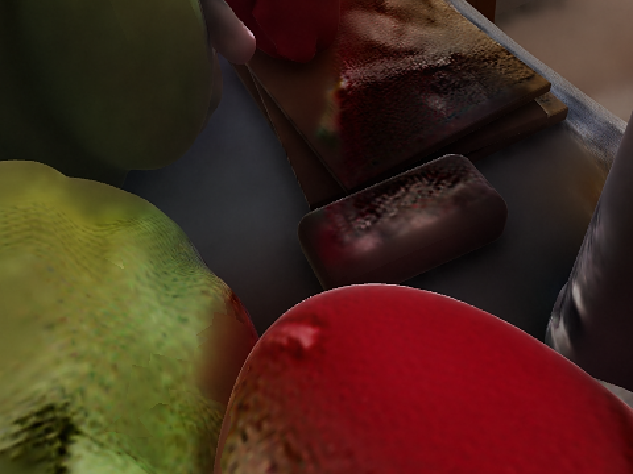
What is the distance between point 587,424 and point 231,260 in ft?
0.66

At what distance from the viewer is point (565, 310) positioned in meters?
0.20

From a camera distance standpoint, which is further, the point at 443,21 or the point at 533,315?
the point at 443,21

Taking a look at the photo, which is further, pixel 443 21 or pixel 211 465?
pixel 443 21

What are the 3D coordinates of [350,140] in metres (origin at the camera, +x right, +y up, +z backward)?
(0.017, 0.048, -0.289)

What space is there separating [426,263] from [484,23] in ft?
0.68

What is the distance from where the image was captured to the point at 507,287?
0.25m

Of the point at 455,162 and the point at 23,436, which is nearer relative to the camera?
the point at 23,436

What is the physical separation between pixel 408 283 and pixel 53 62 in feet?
0.54

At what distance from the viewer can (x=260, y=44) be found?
0.33 metres

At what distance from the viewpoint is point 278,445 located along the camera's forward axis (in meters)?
0.12

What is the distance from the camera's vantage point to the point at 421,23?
1.104ft

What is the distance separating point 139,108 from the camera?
0.709 ft

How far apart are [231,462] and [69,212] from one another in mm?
79

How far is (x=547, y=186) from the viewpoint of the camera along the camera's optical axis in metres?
0.28

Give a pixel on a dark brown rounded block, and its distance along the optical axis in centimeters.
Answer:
(342,252), 24.3 centimeters

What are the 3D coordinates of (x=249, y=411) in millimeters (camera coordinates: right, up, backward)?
(-15, -39, -130)

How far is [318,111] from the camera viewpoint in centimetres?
30.5
